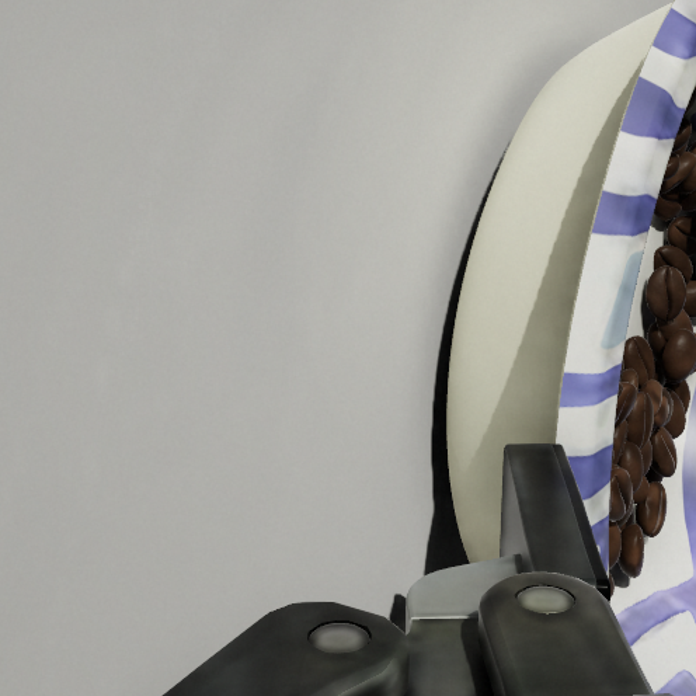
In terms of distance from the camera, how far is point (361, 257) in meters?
0.185

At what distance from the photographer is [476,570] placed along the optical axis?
0.468 feet

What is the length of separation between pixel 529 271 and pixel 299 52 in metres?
0.045

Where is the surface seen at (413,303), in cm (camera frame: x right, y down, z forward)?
(0.9, -0.6, 19.9)

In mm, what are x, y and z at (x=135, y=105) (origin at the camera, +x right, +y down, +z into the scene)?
(-22, -25, 143)

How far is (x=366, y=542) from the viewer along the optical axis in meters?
0.200

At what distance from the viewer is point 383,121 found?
0.603ft

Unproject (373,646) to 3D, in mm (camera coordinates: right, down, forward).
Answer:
(2, 25, 118)

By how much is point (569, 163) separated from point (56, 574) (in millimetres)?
88

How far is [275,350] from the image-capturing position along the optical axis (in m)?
0.172

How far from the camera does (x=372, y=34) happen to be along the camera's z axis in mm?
178

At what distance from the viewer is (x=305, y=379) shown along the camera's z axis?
17.9 cm

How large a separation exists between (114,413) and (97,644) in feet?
0.083

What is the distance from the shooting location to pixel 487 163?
0.211 metres

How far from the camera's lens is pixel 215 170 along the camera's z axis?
15.6 centimetres
